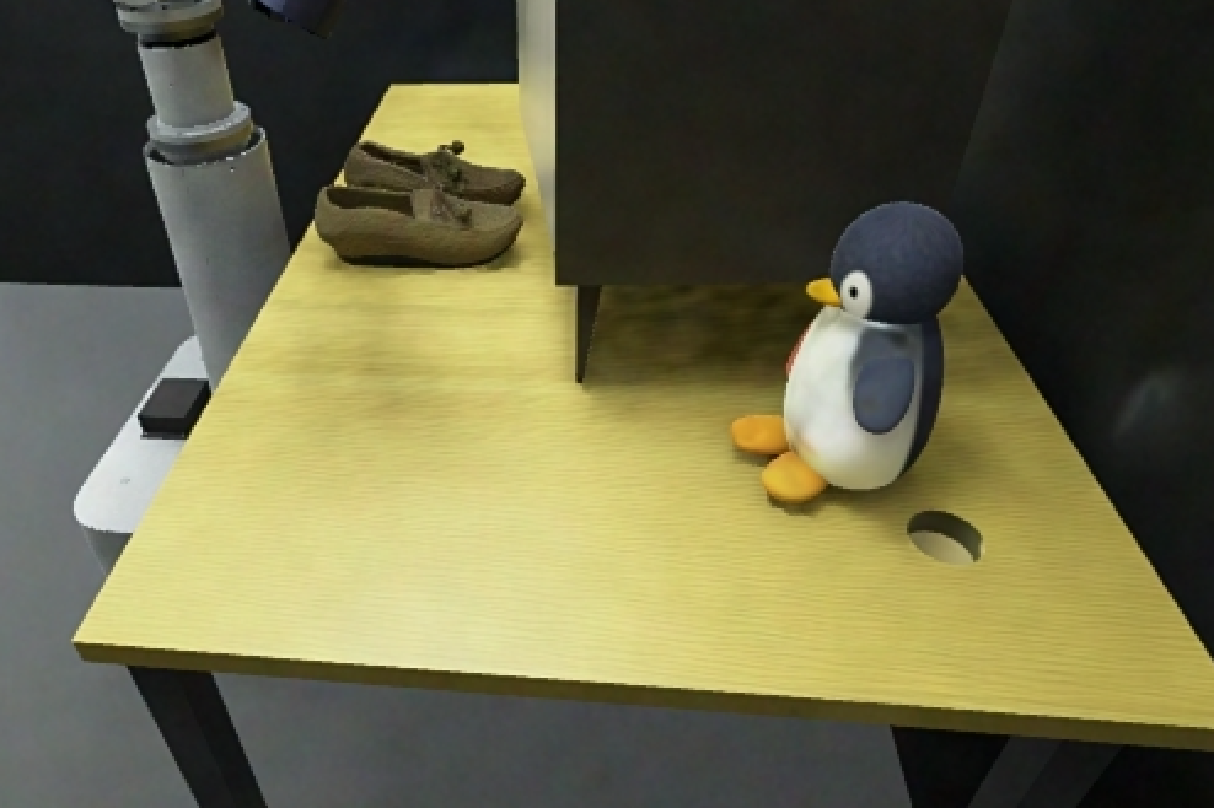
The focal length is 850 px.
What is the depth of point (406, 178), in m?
1.081
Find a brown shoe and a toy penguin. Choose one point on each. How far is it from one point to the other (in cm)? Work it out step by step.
Brown shoe: pixel (477, 239), depth: about 99.1 cm
Toy penguin: pixel (853, 396), depth: about 61.9 cm
Gap across the image: about 32.8 cm
Depth gap = 99.1 - 61.9 = 37.2 cm
Total distance = sqrt(gap across the image^2 + depth gap^2) = sqrt(32.8^2 + 37.2^2) = 49.6 cm
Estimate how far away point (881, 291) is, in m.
0.607
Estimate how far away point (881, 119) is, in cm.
64.9
